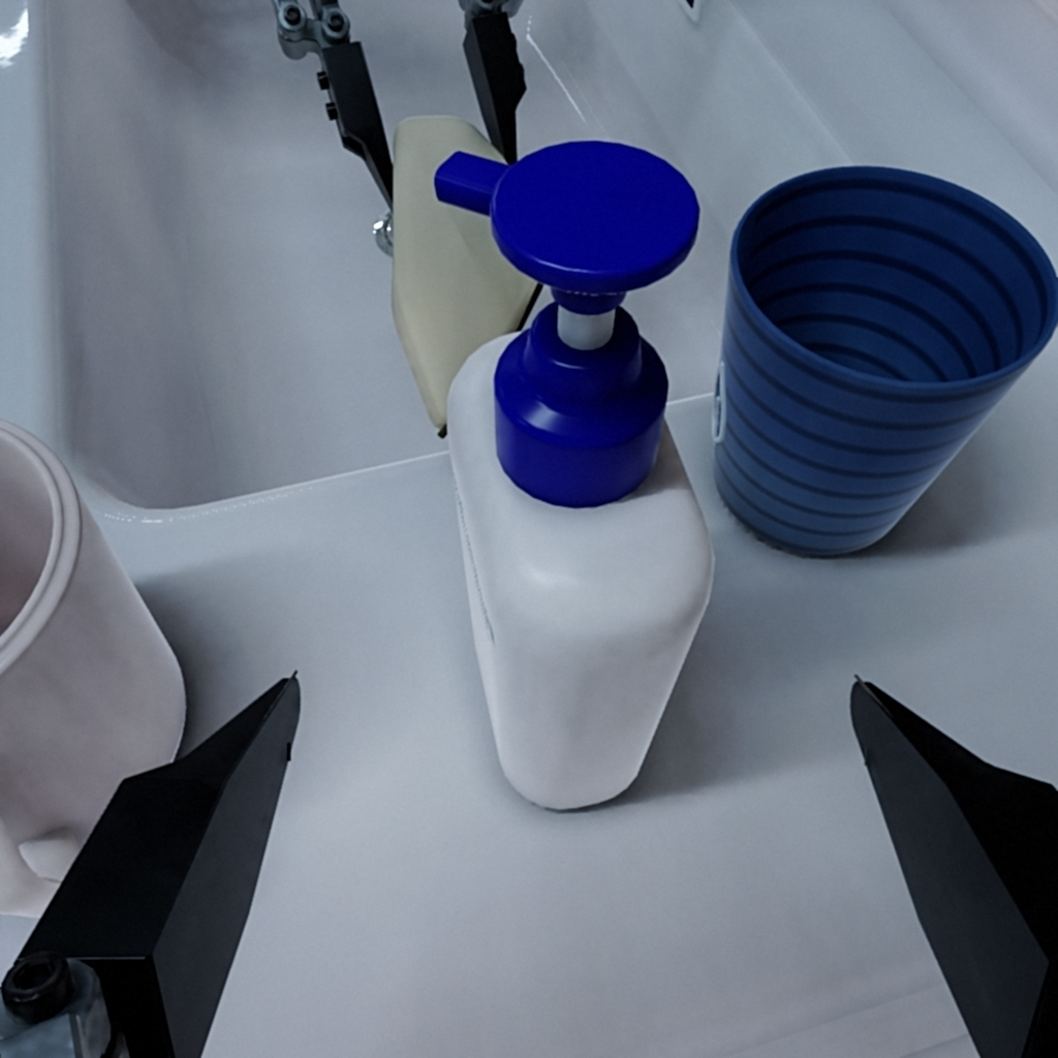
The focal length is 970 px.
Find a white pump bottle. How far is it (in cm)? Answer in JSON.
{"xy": [557, 577], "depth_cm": 16.8}
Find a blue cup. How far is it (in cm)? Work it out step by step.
Position in the image: (829, 268)
Endpoints: (718, 492), (969, 190)
Apparent size = √((969 − 718)² + (492 − 190)²) = 393 px
Real size ≈ 10.9 cm
Depth = focal length × real size / apparent size = 970 × 10.9 / 393 = 26.9 cm
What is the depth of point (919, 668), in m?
0.28
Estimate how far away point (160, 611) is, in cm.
29.2
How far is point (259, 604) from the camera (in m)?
0.29
